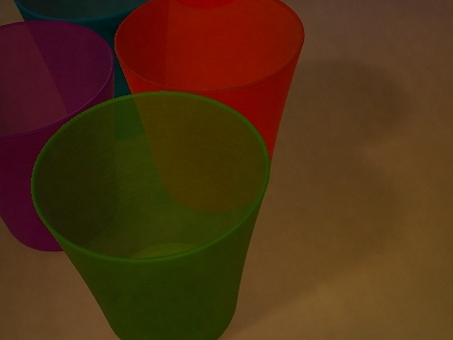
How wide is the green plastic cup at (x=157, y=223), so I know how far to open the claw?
71 mm.
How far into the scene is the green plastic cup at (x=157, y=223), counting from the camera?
244 mm.
